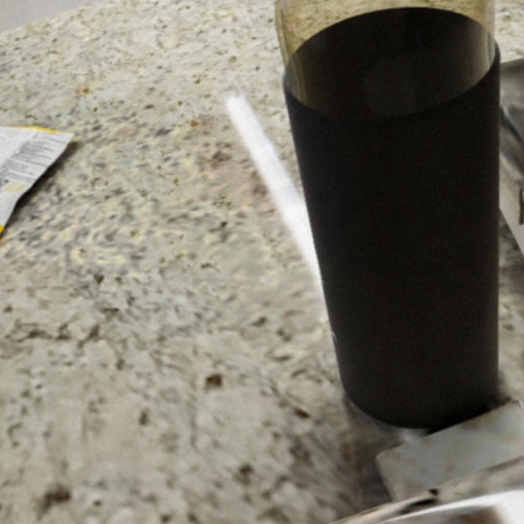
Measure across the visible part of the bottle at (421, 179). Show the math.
True size ≈ 6.7 cm
Edge pixels: (303, 193), (499, 170)
Size in pixels = √((499 − 303)² + (193 − 170)²) = 197 px
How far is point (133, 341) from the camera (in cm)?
43.5
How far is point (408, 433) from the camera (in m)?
0.357
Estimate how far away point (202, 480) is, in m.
0.364
